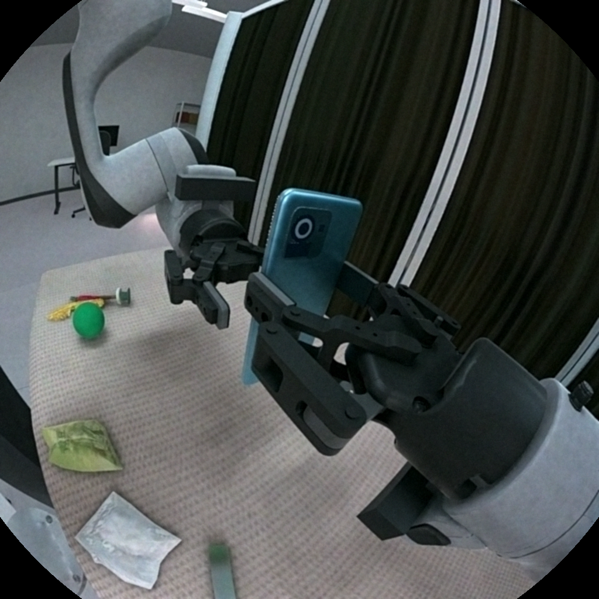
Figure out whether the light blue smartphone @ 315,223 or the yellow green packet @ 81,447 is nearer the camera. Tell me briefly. The light blue smartphone, it seems.
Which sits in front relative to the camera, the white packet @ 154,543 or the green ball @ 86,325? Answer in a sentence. The white packet is closer to the camera.
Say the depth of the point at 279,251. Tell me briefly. Depth: 5.7 inches.
